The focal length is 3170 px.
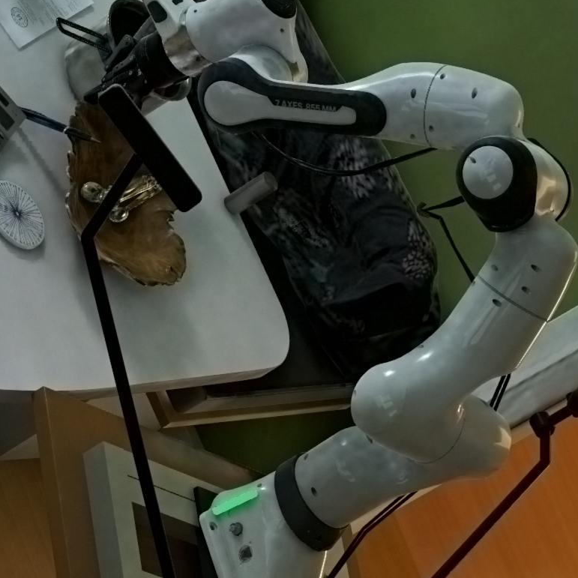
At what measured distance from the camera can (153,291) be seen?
4.507m

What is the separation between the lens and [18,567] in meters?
5.197

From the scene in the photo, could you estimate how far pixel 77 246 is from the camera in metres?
4.416

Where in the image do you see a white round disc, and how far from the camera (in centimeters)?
(2, 209), 430.4 centimeters

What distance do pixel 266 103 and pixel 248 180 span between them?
0.980 metres

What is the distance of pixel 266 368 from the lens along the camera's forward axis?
4.638 meters

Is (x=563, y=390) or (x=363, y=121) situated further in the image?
(x=563, y=390)

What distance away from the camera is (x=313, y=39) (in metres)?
5.301

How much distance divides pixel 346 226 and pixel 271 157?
0.552ft

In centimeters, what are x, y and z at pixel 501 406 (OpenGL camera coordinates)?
(34.5, -19.1, -514.5)

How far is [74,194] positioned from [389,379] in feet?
2.022

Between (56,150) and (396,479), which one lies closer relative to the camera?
(396,479)

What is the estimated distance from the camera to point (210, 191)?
4.753 metres

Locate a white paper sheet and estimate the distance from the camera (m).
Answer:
[29, 11], 4.604 m

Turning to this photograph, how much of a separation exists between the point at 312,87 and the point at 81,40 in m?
0.475

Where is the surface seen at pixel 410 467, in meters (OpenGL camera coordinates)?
(0.158, -0.232, -4.129)

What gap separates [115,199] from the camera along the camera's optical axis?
382.7 cm

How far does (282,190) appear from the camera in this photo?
5144 millimetres
